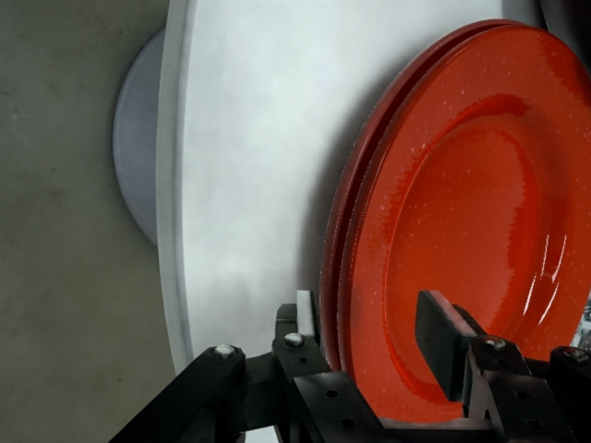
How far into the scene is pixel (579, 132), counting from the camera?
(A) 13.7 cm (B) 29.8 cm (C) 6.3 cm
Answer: (B)
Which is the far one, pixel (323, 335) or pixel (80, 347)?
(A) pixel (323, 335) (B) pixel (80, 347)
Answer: (B)
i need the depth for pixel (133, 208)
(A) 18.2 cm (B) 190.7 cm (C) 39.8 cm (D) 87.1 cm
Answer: (D)
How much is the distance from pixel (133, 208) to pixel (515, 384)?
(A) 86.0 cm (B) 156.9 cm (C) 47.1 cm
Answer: (A)
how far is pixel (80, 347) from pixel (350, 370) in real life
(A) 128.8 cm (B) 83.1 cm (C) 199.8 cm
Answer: (B)
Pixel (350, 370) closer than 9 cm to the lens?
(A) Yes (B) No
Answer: (B)
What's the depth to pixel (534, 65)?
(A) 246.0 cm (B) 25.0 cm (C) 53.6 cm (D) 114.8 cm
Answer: (B)
